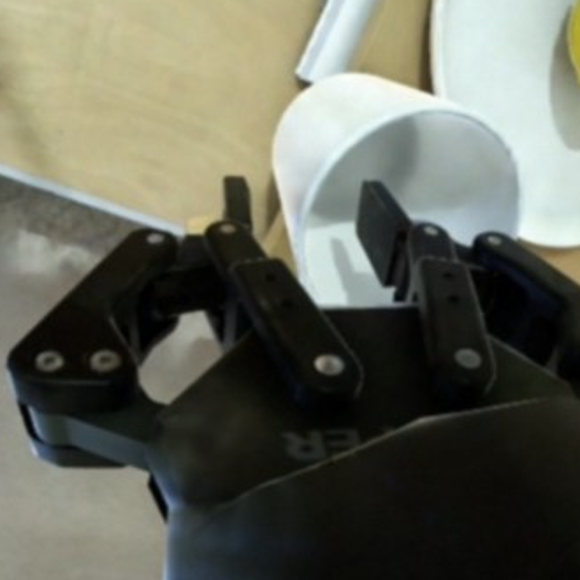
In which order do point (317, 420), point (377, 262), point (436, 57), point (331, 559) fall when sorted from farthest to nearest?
point (436, 57), point (377, 262), point (317, 420), point (331, 559)

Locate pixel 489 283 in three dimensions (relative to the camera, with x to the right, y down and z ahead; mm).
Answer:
(57, 0, 135)

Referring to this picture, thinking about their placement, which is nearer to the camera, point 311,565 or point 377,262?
point 311,565

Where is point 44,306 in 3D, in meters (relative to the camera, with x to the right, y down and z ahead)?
(-0.194, 0.019, 0.367)

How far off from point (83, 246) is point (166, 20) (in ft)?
0.932

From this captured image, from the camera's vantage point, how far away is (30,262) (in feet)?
1.307

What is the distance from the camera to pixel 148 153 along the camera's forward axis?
0.275 metres

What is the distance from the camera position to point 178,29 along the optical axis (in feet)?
0.779

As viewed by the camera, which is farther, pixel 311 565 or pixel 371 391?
pixel 371 391

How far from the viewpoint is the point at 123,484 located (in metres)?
0.283

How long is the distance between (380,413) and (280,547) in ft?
0.137

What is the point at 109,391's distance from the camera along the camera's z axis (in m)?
0.080

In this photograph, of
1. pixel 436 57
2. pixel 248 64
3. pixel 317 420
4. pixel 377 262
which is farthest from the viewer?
pixel 248 64

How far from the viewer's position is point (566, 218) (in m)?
0.311

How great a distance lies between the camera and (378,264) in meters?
0.159

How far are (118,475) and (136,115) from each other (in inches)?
8.66

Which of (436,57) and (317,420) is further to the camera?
(436,57)

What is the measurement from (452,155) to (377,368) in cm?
15.6

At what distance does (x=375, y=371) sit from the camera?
0.302 ft

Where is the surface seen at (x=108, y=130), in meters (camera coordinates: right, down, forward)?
(-0.104, -0.090, 0.262)

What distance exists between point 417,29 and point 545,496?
0.246 metres

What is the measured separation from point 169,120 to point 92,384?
0.222 m

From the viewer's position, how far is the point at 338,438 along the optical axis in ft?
0.257
